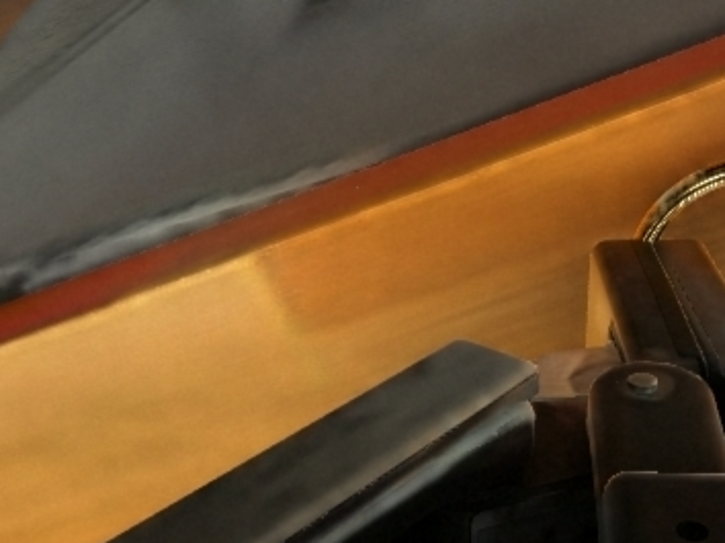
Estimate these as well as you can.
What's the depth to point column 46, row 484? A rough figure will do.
8 inches.
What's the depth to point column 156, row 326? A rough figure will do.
7 inches.
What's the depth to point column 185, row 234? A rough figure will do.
8 inches.
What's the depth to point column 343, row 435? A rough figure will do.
4 inches.
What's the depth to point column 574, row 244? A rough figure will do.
7 inches.
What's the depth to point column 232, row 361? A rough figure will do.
7 inches.
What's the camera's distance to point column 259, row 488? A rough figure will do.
4 inches.
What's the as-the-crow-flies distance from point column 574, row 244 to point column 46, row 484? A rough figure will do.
4 inches.
